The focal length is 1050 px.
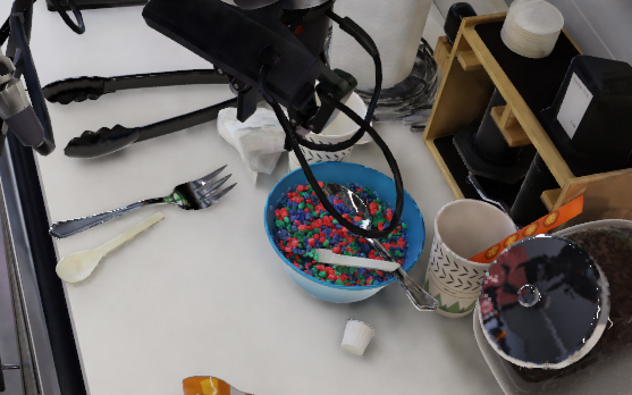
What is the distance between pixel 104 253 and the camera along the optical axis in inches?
44.30

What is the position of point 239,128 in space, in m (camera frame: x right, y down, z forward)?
(-0.086, -0.077, 1.186)

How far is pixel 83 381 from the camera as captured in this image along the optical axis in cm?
109.6

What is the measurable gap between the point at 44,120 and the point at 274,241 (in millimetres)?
696

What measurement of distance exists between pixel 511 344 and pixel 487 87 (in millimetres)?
397

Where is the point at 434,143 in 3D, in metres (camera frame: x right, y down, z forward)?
(0.146, -0.067, 1.304)

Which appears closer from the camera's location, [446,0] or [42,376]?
[42,376]

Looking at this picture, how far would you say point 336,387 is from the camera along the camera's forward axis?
1069mm

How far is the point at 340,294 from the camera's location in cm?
109.8

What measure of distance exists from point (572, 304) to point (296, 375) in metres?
0.290

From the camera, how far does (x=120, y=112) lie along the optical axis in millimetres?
1272

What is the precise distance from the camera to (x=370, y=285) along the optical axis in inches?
42.27

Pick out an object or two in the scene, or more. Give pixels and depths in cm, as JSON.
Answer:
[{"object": "black box", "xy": [608, 127], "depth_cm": 102.8}, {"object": "gravel", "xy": [319, 225], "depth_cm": 114.7}, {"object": "blue bowl", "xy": [337, 296], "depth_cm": 110.9}]

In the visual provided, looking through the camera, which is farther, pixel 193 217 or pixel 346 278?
pixel 193 217

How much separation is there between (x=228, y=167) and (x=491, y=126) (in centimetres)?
31.0

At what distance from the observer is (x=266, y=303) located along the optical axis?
3.683ft

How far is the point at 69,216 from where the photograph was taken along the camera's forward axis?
1.159 metres

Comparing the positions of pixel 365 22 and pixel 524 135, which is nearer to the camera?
pixel 524 135
